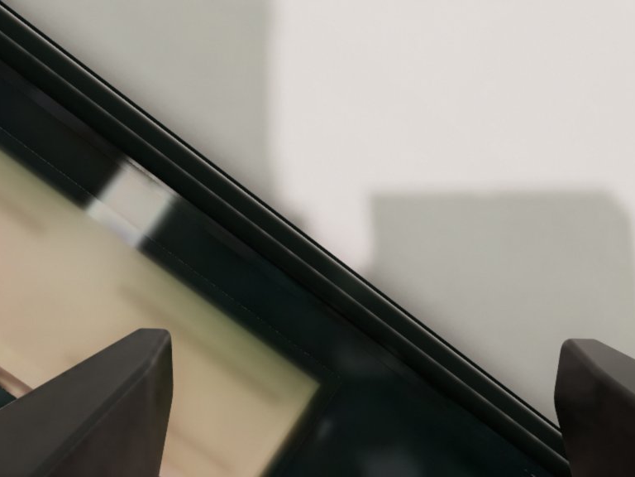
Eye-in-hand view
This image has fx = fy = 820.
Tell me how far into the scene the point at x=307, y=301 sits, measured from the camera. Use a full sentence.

The camera is separated from the point at x=307, y=301 by 138 mm.

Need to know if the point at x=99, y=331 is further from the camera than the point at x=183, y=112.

no

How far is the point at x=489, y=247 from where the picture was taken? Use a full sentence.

Seen from the camera, the point at x=489, y=247 lies at a depth of 168 mm.

